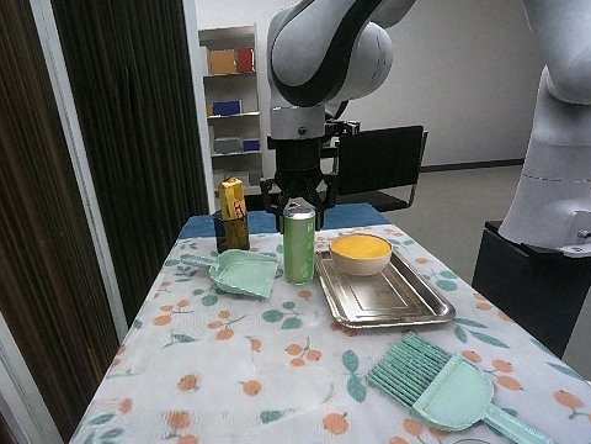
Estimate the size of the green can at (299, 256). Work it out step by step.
Physical size ≈ 14.8 cm
Edge pixels: (299, 206), (299, 284)
Size in pixels = 284 - 206 = 78 px
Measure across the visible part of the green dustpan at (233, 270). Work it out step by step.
Physical size ≈ 19.4 cm
Edge pixels: (181, 260), (274, 278)
Size in pixels = √((274 - 181)² + (278 - 260)²) = 95 px
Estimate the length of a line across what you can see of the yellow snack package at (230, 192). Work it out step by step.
Physical size ≈ 9.7 cm
Edge pixels: (228, 177), (234, 218)
Size in pixels = √((234 - 228)² + (218 - 177)²) = 41 px
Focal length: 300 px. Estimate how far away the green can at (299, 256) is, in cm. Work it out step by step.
Distance = focal length · physical size / size in pixels = 300 · 14.8 / 78 = 56.9 cm
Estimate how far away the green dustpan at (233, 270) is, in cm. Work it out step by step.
Distance = focal length · physical size / size in pixels = 300 · 19.4 / 95 = 61.3 cm
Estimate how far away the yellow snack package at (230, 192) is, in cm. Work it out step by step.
Distance = focal length · physical size / size in pixels = 300 · 9.7 / 41 = 71.0 cm
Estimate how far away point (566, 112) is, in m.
0.59
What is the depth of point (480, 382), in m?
0.35
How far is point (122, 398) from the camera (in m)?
0.38
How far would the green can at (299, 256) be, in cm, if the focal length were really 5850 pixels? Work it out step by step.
Distance = focal length · physical size / size in pixels = 5850 · 14.8 / 78 = 1110.0 cm
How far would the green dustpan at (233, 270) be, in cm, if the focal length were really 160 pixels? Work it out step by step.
Distance = focal length · physical size / size in pixels = 160 · 19.4 / 95 = 32.7 cm
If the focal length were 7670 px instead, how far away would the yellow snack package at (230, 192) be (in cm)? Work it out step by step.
Distance = focal length · physical size / size in pixels = 7670 · 9.7 / 41 = 1814.6 cm
